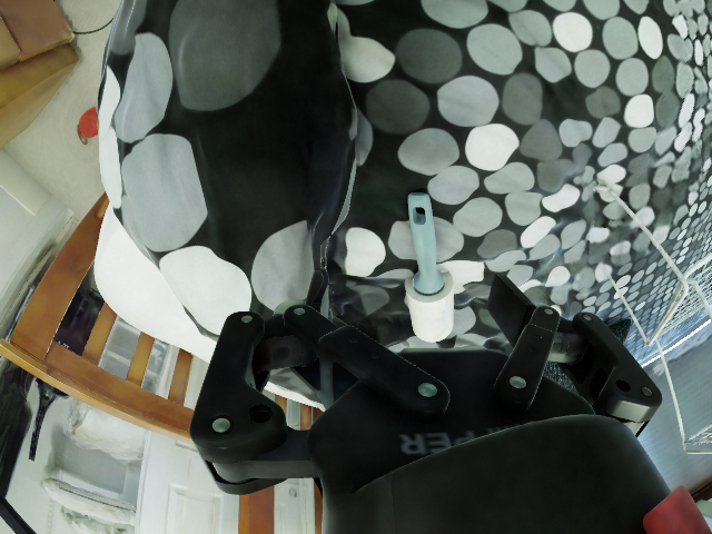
The camera is separated from the white wire shelf rack at (658,332) by 30.3 cm.
The range from the camera to pixel (583,454) is 3.2 cm.
Measured from the camera, pixel (221,397) is 7.2 cm away.
The camera is separated from pixel (365,275) by 38.8 cm.
Of pixel (170,61) and pixel (560,436), the lower depth value goes to pixel (560,436).
Of pixel (442,70) and pixel (641,409), nearest the camera position is pixel (641,409).
The straight-line distance between the white wire shelf rack at (658,332) and pixel (442,70) is 44.2 cm.
